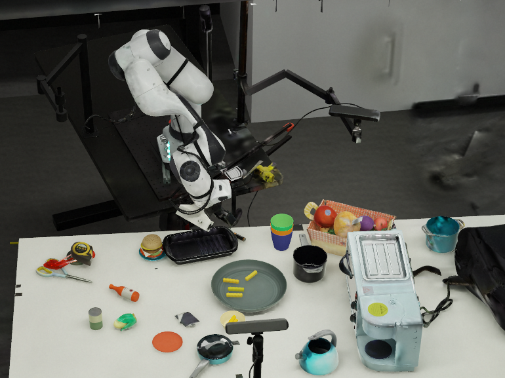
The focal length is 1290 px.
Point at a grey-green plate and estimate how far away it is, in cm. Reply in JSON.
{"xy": [273, 290], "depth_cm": 426.9}
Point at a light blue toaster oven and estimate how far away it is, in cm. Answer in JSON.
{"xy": [398, 340], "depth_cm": 388.5}
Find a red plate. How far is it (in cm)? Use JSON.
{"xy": [172, 340], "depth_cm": 409.3}
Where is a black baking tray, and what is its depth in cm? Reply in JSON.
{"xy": [184, 247], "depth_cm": 445.9}
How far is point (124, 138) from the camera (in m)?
4.88
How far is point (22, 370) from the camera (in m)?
4.00
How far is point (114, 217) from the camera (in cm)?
582.6
